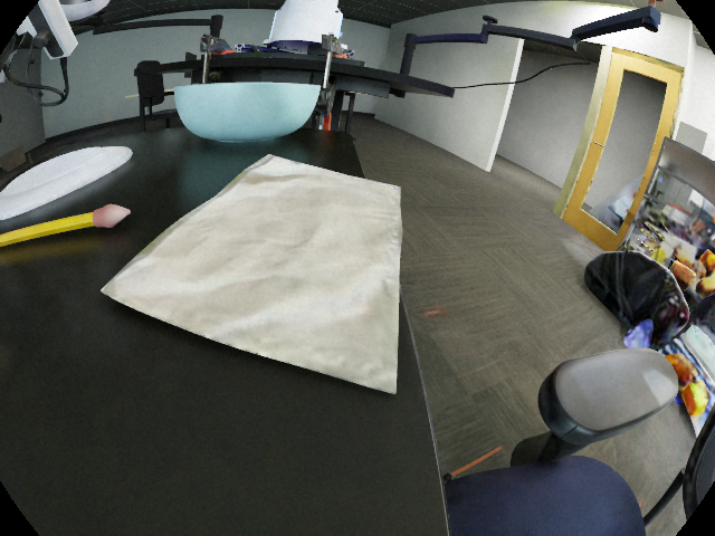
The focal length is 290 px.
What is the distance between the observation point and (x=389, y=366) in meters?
0.077

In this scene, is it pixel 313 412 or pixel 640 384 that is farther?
pixel 640 384

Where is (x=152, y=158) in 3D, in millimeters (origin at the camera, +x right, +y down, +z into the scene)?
(-197, -106, 213)

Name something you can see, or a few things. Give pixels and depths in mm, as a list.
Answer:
- white plate (45, 188): 127 mm
- yellow pencil (114, 217): 107 mm
- beige paper sheet (241, 250): 111 mm
- light blue bowl (259, 105): 220 mm

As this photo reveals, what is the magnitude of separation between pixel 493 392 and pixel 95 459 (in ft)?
3.389

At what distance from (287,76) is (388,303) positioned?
1.614 feet

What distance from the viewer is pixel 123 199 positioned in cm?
13.9

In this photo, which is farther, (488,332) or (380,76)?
(488,332)

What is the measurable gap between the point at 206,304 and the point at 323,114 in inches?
15.43

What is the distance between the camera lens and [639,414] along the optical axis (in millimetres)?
142

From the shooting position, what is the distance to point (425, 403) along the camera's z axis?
0.230 feet

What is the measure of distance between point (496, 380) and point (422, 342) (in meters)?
0.310

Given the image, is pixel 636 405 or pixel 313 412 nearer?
pixel 313 412

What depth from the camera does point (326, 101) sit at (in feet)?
1.200

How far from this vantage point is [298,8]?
38.9 cm

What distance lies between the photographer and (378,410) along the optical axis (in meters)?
0.067

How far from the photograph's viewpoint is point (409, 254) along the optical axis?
148.4cm

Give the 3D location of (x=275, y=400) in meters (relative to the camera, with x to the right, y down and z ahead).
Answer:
(-0.021, 0.033, 0.065)
